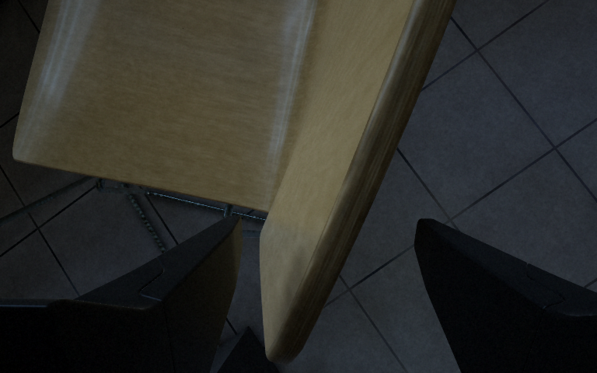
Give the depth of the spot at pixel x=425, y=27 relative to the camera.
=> Approximately 0.077 metres.
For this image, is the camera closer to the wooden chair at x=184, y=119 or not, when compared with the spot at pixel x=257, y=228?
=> Yes.
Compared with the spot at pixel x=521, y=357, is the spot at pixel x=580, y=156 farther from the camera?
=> Yes.
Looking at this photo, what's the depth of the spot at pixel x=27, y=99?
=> Approximately 0.509 metres.
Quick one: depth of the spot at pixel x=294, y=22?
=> Approximately 0.492 metres.
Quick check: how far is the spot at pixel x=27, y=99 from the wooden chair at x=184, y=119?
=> Approximately 0.231 metres.
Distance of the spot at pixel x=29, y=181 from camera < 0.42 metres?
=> No.
